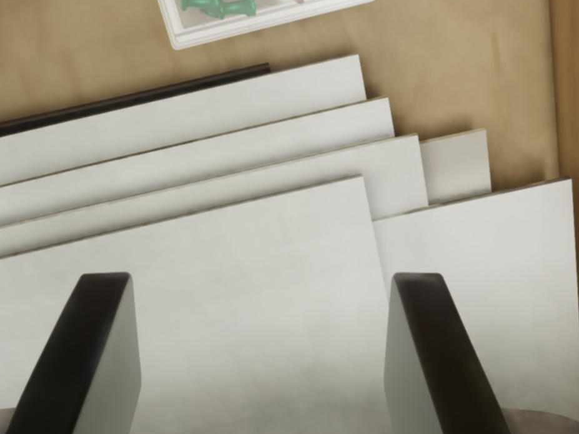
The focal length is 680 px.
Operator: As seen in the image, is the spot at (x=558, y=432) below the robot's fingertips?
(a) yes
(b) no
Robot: (a)
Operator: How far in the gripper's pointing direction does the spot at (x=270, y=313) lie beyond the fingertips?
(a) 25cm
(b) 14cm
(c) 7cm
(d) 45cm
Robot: (b)
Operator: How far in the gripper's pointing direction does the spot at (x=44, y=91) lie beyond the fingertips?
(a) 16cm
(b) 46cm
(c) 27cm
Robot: (a)
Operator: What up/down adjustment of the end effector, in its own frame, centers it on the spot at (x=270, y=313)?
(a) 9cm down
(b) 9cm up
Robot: (a)
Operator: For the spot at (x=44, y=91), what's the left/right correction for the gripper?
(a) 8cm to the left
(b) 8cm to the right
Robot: (a)
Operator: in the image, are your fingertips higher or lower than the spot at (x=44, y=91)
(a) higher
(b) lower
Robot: (b)
